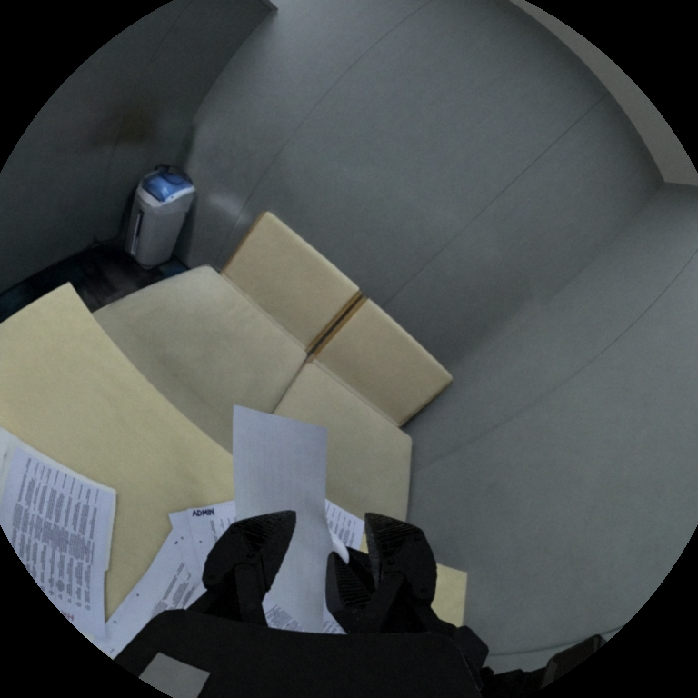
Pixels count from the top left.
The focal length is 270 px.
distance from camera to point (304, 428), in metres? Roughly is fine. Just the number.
0.23

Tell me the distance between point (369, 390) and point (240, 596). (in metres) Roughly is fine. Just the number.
1.50

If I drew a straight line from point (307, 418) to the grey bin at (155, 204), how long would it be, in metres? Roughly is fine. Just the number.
1.47

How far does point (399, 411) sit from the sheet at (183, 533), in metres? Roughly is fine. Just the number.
1.40

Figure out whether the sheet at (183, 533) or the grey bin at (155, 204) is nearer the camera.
sheet

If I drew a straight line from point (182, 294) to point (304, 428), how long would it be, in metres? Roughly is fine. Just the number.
1.10

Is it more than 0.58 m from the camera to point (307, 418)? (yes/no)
yes

